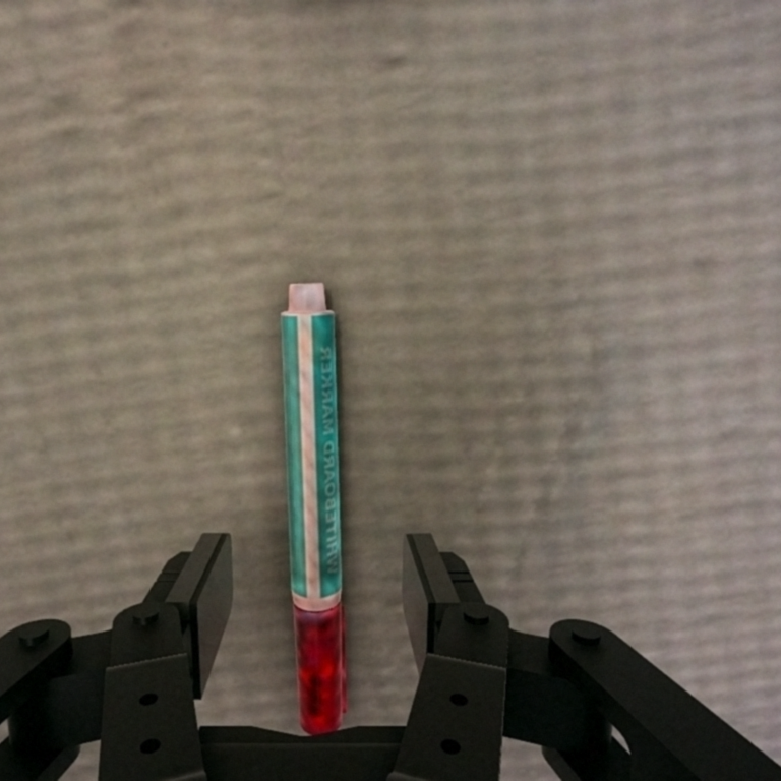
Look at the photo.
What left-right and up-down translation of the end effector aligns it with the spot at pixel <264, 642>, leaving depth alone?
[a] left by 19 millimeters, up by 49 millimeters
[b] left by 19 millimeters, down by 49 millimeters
[b]
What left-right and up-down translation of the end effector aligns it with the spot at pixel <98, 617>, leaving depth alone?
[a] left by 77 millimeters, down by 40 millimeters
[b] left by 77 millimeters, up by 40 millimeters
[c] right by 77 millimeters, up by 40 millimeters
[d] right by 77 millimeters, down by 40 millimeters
[a]
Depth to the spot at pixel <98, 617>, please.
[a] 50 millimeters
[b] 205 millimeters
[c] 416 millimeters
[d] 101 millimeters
[b]
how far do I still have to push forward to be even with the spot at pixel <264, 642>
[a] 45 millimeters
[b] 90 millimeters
[a]
